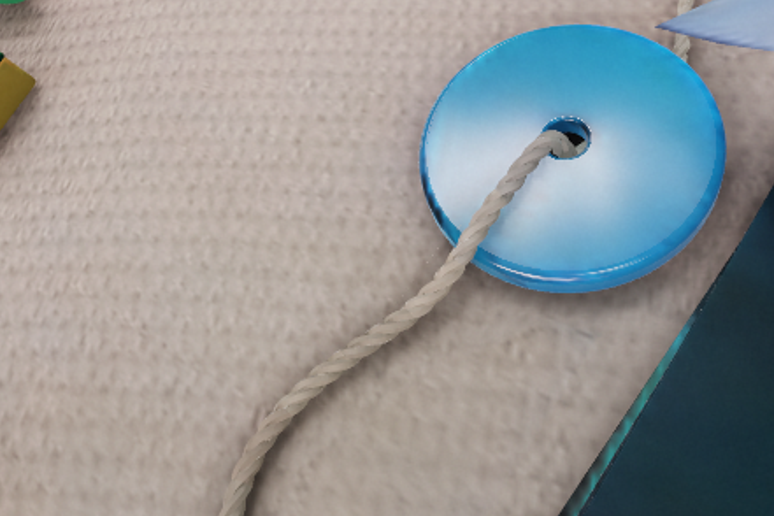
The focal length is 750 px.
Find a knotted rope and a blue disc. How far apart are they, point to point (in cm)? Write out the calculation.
Knotted rope: at (478, 220), depth ≈ 24.3 cm
Blue disc: at (601, 227), depth ≈ 23.9 cm
Gap in the image plane ≈ 3.9 cm
Depth gap = 24.3 - 23.9 = 0.4 cm
Distance = sqrt(gap in the image plane^2 + depth gap^2) = sqrt(3.9^2 + 0.4^2) = 3.9 cm
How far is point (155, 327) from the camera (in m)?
0.264
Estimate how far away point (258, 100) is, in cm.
30.8
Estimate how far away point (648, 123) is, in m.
0.252
